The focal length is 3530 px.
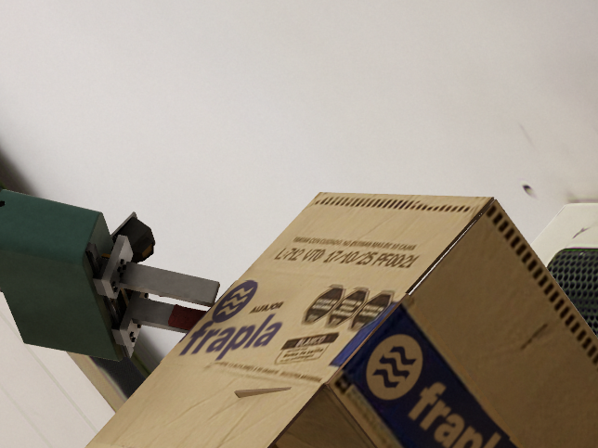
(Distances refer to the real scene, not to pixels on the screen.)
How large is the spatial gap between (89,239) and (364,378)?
25.7 centimetres

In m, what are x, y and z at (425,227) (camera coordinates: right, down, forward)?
(0.083, 0.002, 2.320)

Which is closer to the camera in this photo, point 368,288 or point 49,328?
point 368,288

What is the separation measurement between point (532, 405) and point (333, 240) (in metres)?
0.188

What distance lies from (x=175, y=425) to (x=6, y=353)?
1.079 metres

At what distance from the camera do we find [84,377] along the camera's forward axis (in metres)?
3.313

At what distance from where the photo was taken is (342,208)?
95.98 inches

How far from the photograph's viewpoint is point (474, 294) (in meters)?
2.286

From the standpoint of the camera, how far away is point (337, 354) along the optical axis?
2.252m

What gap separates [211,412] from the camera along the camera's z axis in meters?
2.310

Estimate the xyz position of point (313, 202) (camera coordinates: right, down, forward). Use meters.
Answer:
(0.010, -0.015, 2.480)

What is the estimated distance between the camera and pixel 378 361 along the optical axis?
7.378 ft

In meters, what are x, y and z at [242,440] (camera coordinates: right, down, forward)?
(-0.036, 0.138, 2.245)

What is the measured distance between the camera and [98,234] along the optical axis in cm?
241.7

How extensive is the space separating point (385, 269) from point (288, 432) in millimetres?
125

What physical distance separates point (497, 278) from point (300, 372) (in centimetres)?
14.4

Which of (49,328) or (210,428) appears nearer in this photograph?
(210,428)

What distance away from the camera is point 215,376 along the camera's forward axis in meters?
2.351

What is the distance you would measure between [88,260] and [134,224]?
8.0 cm

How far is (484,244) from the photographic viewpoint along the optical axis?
228.7cm
